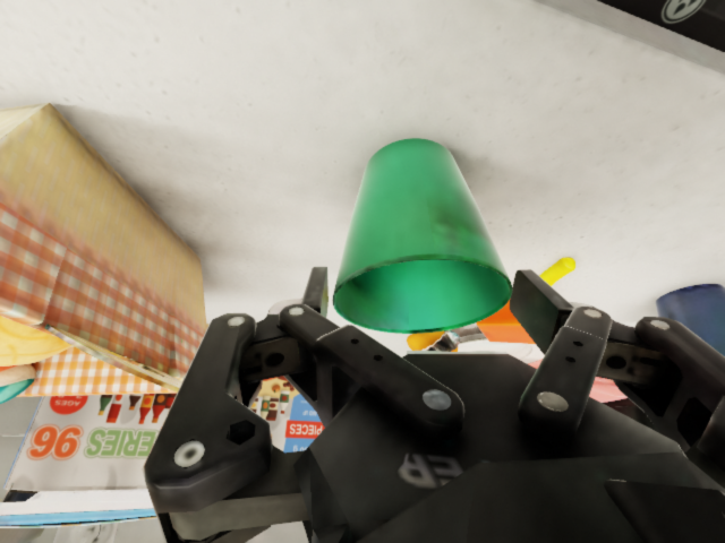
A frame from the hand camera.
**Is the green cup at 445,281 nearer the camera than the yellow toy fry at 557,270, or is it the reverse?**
The green cup.

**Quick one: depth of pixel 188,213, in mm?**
Close to 228 mm.

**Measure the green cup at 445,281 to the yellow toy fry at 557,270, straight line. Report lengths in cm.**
That's roughly 14.0 cm.

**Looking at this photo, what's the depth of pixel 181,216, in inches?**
It's 9.1 in away.

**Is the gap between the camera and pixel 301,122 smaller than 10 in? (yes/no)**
Yes

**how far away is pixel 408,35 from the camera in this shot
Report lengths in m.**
The camera is 0.135 m from pixel 408,35.

